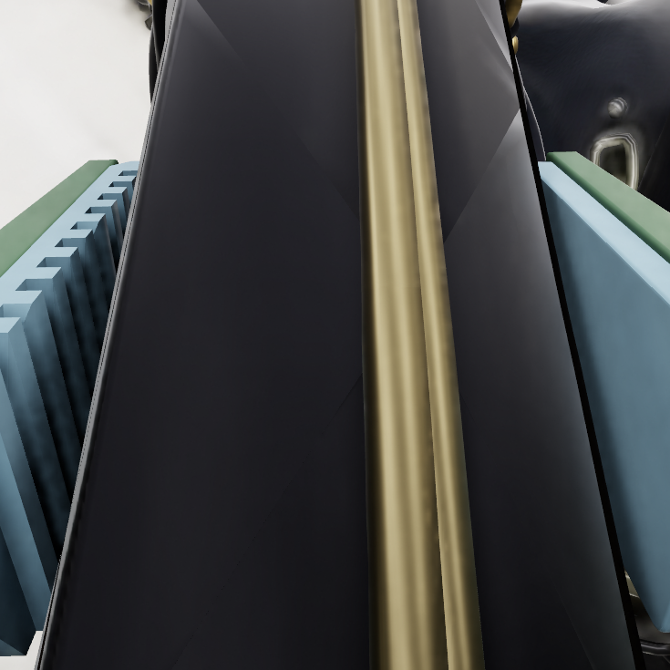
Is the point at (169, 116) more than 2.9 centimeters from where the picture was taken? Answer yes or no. yes
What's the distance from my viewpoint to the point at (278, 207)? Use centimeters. about 4.6 centimeters
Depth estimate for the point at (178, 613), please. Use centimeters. about 3.4 centimeters
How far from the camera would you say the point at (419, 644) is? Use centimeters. about 3.3 centimeters
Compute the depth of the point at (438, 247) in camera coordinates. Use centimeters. about 4.6 centimeters
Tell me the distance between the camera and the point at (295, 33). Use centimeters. about 5.5 centimeters
